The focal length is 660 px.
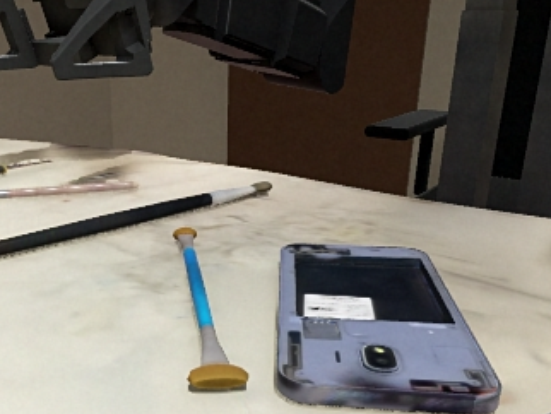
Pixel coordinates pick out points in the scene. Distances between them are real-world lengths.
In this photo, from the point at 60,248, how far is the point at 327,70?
0.528m

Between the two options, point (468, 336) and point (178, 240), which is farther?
point (178, 240)

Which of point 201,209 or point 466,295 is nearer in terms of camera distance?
point 466,295

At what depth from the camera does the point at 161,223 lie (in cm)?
43.5

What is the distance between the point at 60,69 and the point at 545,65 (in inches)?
22.38

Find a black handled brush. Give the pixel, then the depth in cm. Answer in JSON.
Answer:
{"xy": [207, 201], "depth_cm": 46.5}

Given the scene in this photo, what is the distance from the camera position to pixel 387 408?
9.10 inches

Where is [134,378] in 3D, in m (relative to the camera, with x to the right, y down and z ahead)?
(-0.054, 0.065, 0.243)

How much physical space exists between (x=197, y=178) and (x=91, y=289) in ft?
0.801

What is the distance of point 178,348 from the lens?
269 millimetres

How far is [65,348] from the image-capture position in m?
0.263

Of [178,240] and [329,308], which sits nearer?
[329,308]

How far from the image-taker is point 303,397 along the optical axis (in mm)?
231

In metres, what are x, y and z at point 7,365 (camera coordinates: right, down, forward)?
(-0.106, 0.062, 0.247)

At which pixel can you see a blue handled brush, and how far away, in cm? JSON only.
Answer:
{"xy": [213, 360], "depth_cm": 24.8}

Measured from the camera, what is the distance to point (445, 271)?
14.54 inches

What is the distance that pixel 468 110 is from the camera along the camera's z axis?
2.784 ft

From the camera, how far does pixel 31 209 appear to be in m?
0.456

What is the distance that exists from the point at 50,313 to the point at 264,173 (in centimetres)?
31.1
